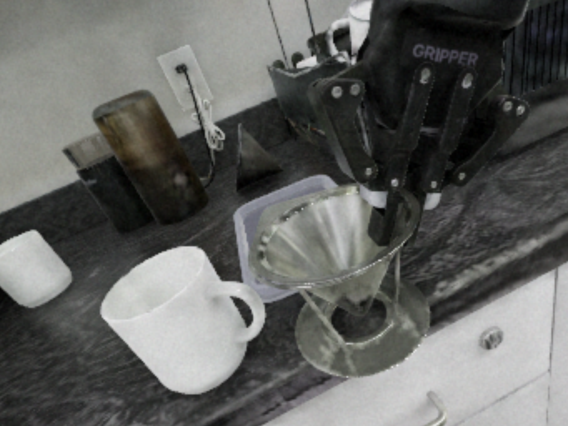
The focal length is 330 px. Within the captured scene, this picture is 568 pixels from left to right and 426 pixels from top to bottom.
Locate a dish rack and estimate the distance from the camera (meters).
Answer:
(292, 100), 0.626 meters

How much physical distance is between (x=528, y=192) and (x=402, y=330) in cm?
21.1

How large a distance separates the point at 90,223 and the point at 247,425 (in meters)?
0.647

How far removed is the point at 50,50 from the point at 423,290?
0.751m

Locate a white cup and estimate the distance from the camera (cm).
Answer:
(155,315), 20.6 cm

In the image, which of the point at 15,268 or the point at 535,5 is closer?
the point at 535,5

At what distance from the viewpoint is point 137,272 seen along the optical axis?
0.268 meters

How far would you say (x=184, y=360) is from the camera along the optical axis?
0.224 meters

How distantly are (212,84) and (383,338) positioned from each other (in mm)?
663

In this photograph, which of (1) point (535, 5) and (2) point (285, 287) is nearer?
(2) point (285, 287)

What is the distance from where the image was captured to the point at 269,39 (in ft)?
2.396

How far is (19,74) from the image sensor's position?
644 mm

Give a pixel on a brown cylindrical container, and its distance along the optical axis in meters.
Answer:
[169,195], 0.554 meters

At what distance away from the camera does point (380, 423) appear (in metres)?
0.306

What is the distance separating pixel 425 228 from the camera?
322 mm

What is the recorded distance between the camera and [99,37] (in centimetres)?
65.6

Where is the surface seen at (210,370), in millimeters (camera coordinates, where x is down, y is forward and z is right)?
(116, 234, -51)

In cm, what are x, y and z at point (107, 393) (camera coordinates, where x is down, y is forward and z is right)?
(16.0, 28.4, -15.1)

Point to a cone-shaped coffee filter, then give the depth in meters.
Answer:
(333,225), 0.251 meters

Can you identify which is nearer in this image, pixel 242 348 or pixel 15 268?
pixel 242 348

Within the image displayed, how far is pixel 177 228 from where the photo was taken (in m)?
0.558

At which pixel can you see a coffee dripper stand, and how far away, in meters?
[395, 331], 0.216 meters
